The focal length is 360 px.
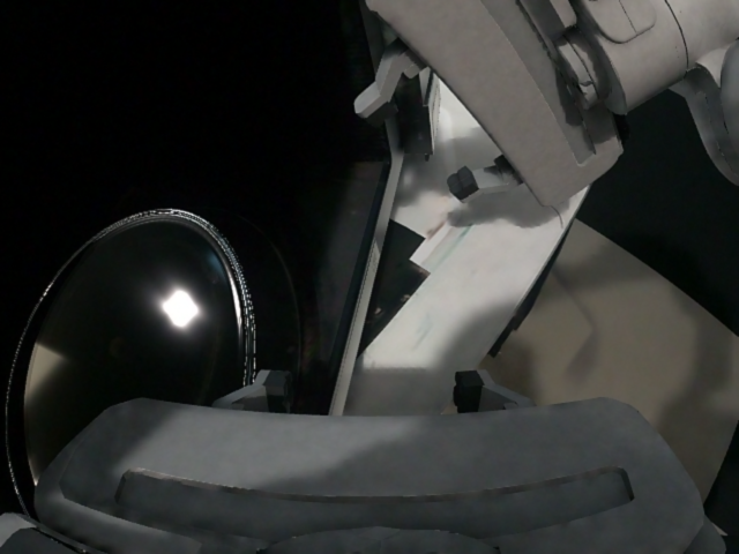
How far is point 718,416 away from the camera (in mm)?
705

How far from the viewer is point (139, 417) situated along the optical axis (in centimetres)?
10.0

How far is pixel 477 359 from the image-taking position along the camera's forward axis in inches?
10.30

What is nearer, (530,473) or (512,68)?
(530,473)

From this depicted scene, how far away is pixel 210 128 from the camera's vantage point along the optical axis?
30.0 cm

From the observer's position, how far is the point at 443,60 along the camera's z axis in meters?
0.141

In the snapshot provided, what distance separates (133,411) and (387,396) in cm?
19.0

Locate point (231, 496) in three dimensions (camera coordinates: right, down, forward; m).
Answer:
(-0.036, 0.058, 0.077)

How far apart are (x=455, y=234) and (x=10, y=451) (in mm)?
543

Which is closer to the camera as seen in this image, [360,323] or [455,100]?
[360,323]

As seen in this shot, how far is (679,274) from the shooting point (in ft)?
3.189

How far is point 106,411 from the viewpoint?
9.8cm

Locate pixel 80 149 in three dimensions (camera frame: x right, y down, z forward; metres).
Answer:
(-0.392, -0.173, 0.354)

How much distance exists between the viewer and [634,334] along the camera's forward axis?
0.924m

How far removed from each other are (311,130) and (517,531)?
300 millimetres

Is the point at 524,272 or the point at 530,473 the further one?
the point at 524,272

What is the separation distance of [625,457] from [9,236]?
0.560 metres
